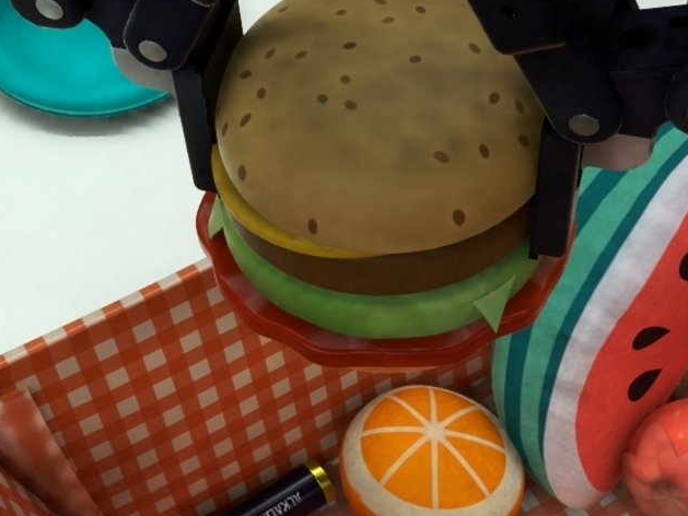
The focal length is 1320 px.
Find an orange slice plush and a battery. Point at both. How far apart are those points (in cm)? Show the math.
Orange slice plush: at (446, 464), depth ≈ 36.6 cm
Battery: at (299, 488), depth ≈ 39.1 cm
Gap across the image ≈ 4.3 cm
Depth gap = 39.1 - 36.6 = 2.5 cm
Total distance = sqrt(gap across the image^2 + depth gap^2) = sqrt(4.3^2 + 2.5^2) = 5.0 cm
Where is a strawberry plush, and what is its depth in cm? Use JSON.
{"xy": [669, 478], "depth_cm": 36.3}
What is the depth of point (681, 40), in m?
0.213
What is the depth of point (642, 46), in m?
0.215
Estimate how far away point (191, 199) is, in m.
0.480
